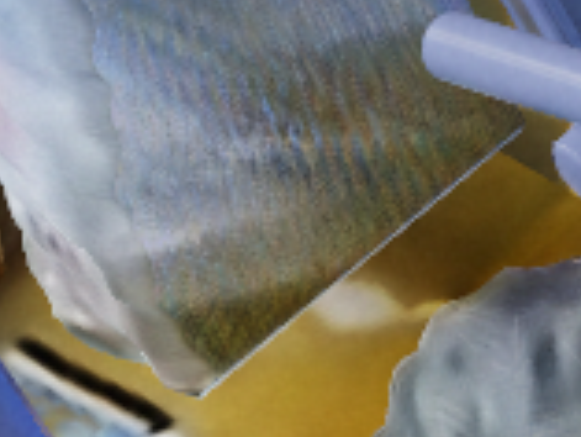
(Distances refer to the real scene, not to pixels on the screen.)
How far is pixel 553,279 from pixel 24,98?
Straight line: 14.3 in.
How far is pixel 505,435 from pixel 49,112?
Straight line: 13.8 in.
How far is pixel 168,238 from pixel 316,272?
Straight line: 1.6 in.
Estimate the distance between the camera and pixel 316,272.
About 43.4 in from the camera.
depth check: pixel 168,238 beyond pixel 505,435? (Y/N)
N
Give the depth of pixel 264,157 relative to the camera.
I'd say 42.5 in.
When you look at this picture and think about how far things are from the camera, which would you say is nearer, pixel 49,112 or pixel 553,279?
I'd say pixel 49,112.
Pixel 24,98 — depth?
Its depth is about 41.6 in.
